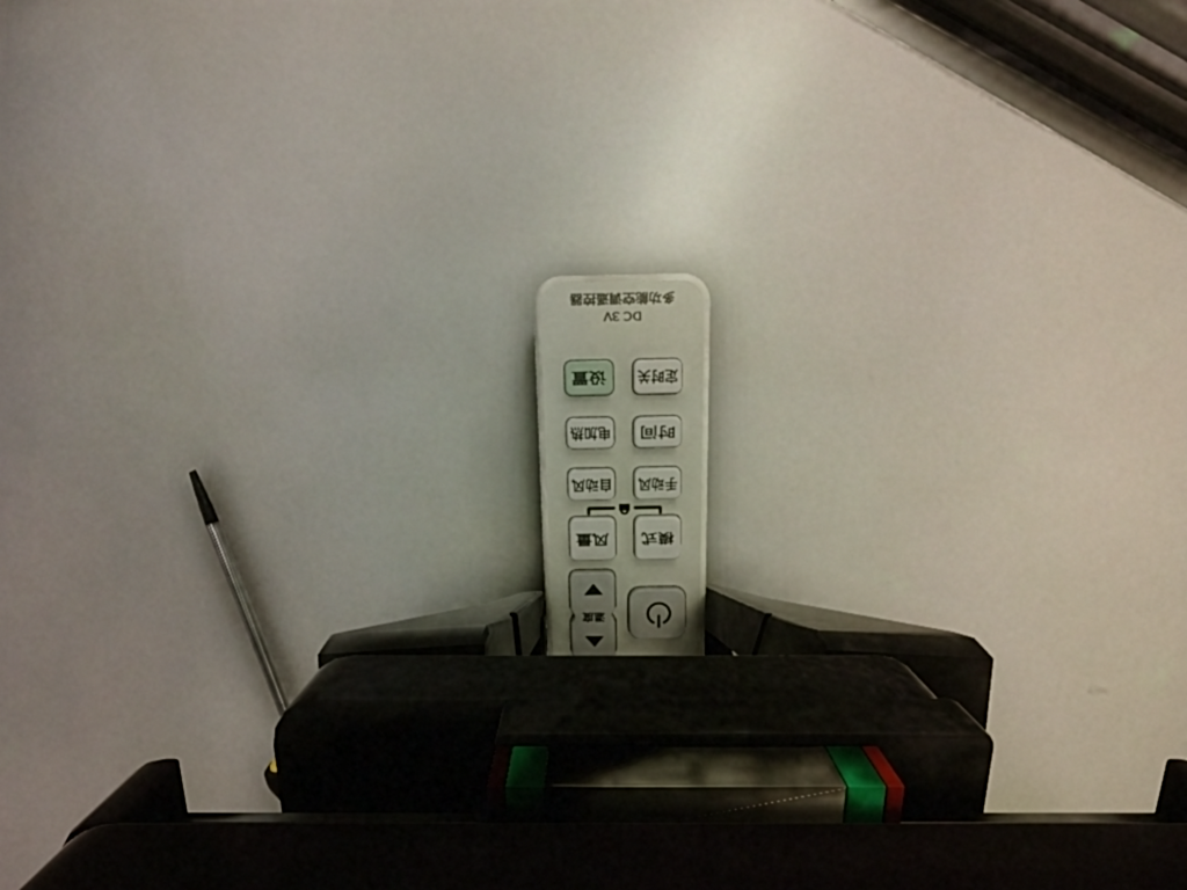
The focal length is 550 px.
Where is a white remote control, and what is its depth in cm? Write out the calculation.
Location: (631, 367)
Opposite edges: (540, 464), (706, 464)
Span in pixels = 706 - 540 = 166 px
Actual span ~ 3.5 cm
Depth = focal length * actual span / span in pixels = 550 * 3.5 / 166 = 11.6 cm
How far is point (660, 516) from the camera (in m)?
0.117
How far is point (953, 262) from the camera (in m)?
0.131
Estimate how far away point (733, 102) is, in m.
0.127
